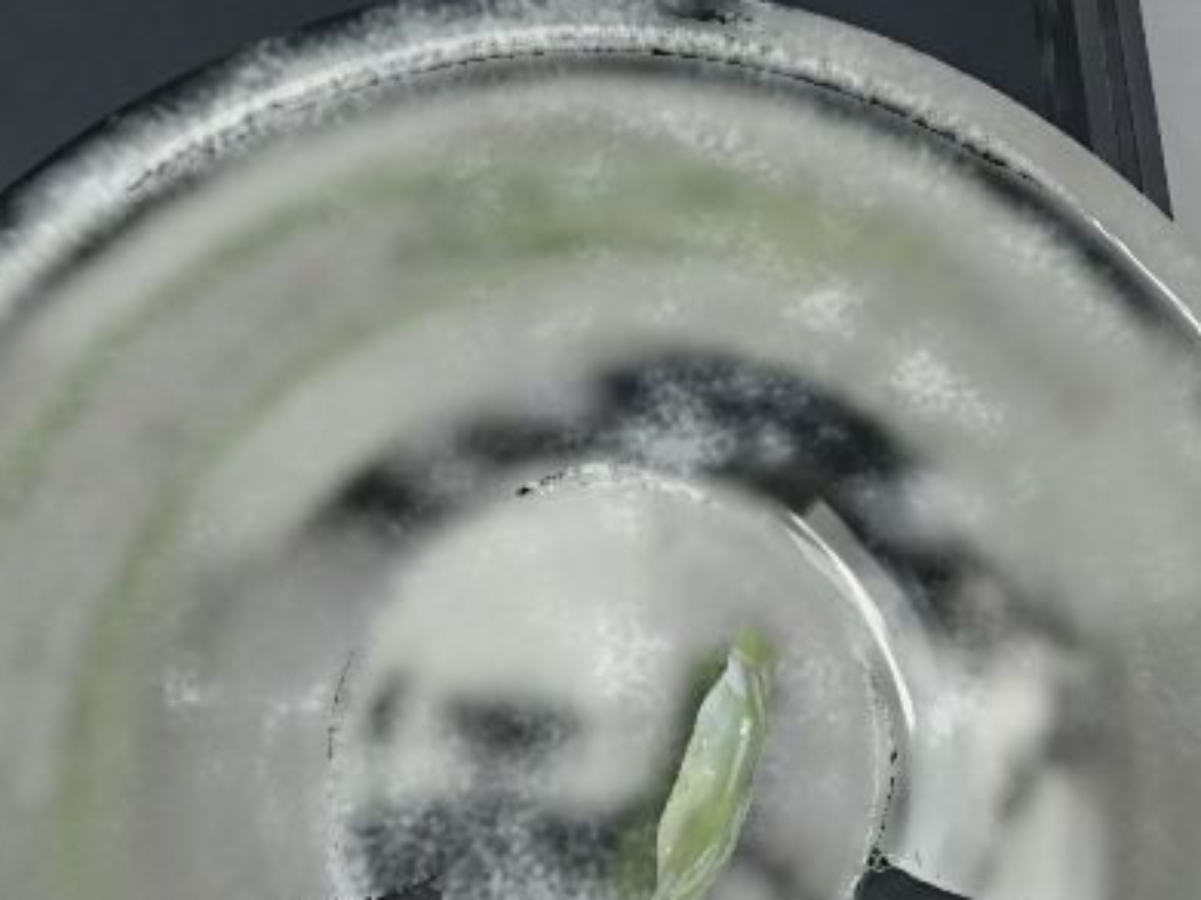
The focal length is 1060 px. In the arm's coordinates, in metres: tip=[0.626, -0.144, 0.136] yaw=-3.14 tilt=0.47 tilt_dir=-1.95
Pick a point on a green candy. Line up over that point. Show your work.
Green candy: pixel (717, 738)
Spot straight below the gripper: (607, 838)
Error right in the image: about 0.019 m
Error up in the image: about 0.020 m
Image right, in the arm's axes = (cos(yaw), sin(yaw)) = (cos(-3.14), sin(-3.14)) = (-1.000, -0.002)
Image up, in the arm's axes = (-sin(yaw), cos(yaw)) = (0.002, -1.000)
Move = error right * image right + error up * image up = 0.019 * (-1.000, -0.002) + 0.020 * (0.002, -1.000) = (-0.019, -0.020) m
Target = tip + move = (0.626, -0.144) + (-0.019, -0.020) = (0.607, -0.164) m
Length of the move = sqrt((-0.019)^2 + (-0.020)^2) = 0.028 m
Lined up before the move (within 0.02 m)? 0.028 >= 0.02, so no
